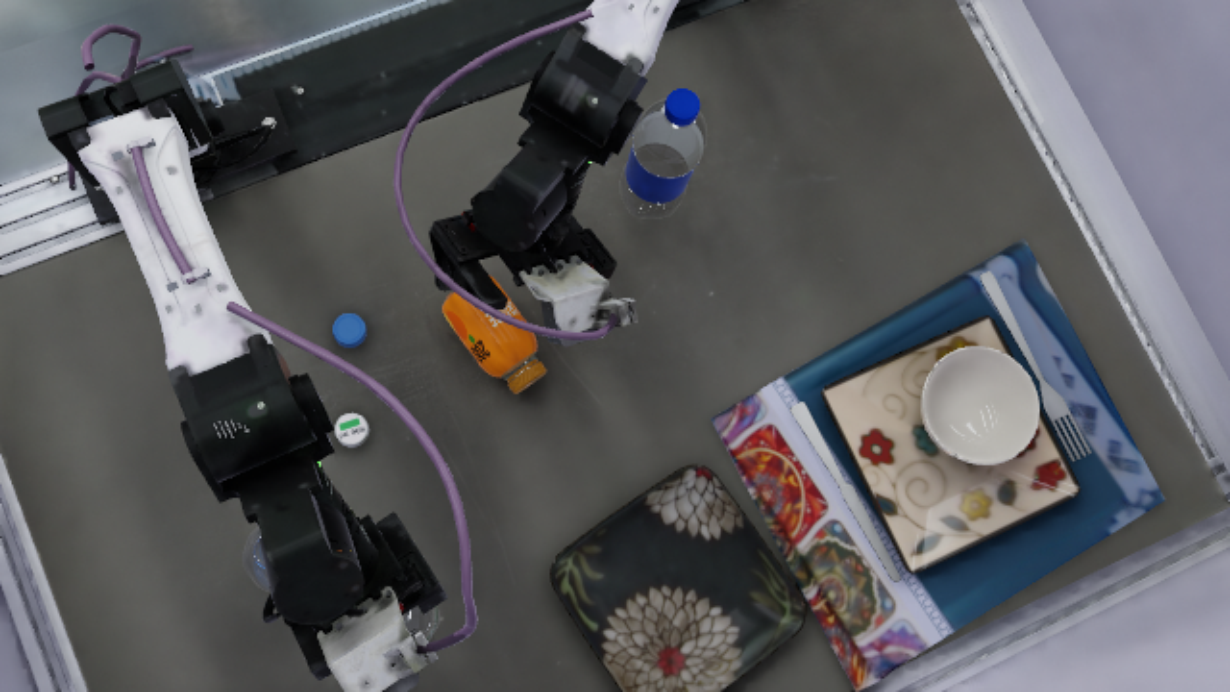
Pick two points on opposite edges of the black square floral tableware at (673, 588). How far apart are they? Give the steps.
Physical span ≈ 19.7 cm
Endpoints: (618, 509), (737, 680)
Apparent span = √((737 − 618)² + (680 − 509)²) = 208 px
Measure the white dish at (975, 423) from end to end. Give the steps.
Physical span ≈ 11.7 cm
Endpoints: (980, 346), (980, 464)
Apparent span = 464 − 346 = 118 px
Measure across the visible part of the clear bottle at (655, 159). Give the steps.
Physical span ≈ 6.3 cm
Endpoints: (630, 149), (691, 173)
Apparent span = √((691 − 630)² + (173 − 149)²) = 66 px
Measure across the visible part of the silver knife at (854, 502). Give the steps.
Physical span ≈ 20.2 cm
Endpoints: (795, 404), (901, 580)
Apparent span = √((901 − 795)² + (580 − 404)²) = 205 px
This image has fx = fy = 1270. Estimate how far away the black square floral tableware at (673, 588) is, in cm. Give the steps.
Distance from the camera = focal length × physical span / apparent span = 1270 × 19.7 / 208 = 120.3 cm
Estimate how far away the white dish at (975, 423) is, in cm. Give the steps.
Distance from the camera = focal length × physical span / apparent span = 1270 × 11.7 / 118 = 125.9 cm
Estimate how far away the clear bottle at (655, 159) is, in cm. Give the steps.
Distance from the camera = focal length × physical span / apparent span = 1270 × 6.3 / 66 = 121.2 cm
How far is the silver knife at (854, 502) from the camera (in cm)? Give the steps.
Distance from the camera = focal length × physical span / apparent span = 1270 × 20.2 / 205 = 125.1 cm
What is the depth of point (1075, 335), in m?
1.339
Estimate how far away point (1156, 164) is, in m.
1.338
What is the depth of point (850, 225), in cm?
134.4
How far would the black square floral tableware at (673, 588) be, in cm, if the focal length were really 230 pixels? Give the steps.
Distance from the camera = focal length × physical span / apparent span = 230 × 19.7 / 208 = 21.8 cm
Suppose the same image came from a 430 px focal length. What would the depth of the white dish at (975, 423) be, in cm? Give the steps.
Distance from the camera = focal length × physical span / apparent span = 430 × 11.7 / 118 = 42.6 cm
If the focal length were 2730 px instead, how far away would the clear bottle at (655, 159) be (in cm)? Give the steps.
Distance from the camera = focal length × physical span / apparent span = 2730 × 6.3 / 66 = 260.6 cm
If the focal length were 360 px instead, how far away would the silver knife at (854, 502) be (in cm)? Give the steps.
Distance from the camera = focal length × physical span / apparent span = 360 × 20.2 / 205 = 35.5 cm
